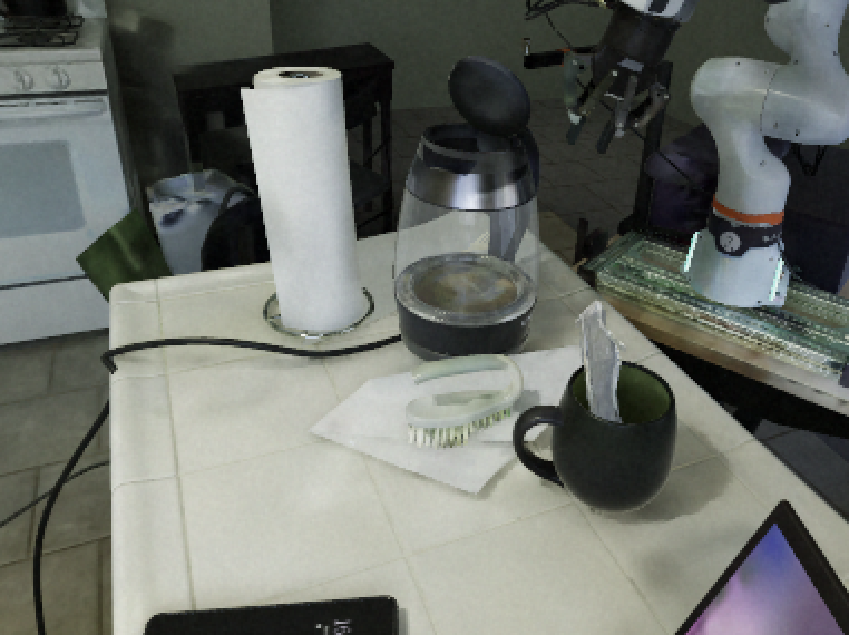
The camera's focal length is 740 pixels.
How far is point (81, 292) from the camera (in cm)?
229.2
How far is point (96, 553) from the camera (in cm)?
165.4
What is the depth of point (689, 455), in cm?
70.2
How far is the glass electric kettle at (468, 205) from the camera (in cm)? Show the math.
Actual size ≈ 13.8 cm
Edge pixels: (401, 204), (536, 207)
Size in pixels = sqrt((536 - 401)^2 + (207 - 204)^2) = 135 px
Depth = focal length * actual size / size in pixels = 740 * 13.8 / 135 = 75.6 cm
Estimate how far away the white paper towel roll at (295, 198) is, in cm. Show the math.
Actual size ≈ 9.5 cm
Edge pixels: (260, 202), (351, 193)
Size in pixels = sqrt((351 - 260)^2 + (202 - 193)^2) = 91 px
Depth = focal length * actual size / size in pixels = 740 * 9.5 / 91 = 77.3 cm
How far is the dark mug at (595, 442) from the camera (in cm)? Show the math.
Actual size ≈ 12.2 cm
Edge pixels: (567, 489), (643, 365)
Size in pixels = sqrt((643 - 567)^2 + (489 - 365)^2) = 145 px
Depth = focal length * actual size / size in pixels = 740 * 12.2 / 145 = 62.3 cm
